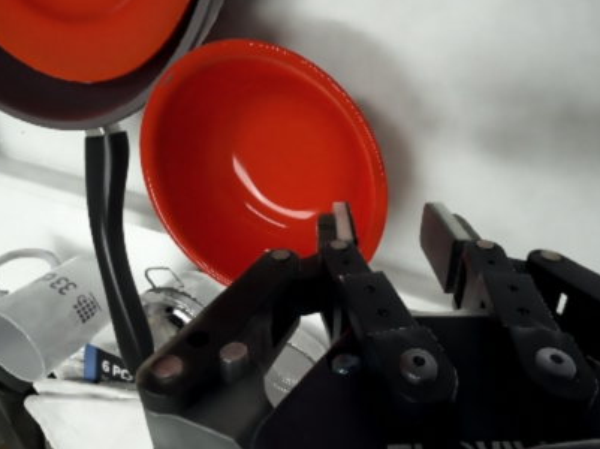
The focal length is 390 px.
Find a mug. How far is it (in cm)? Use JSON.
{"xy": [78, 307], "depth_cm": 37.1}
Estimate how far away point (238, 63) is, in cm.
22.5
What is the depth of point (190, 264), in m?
0.371
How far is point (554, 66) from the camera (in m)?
0.209
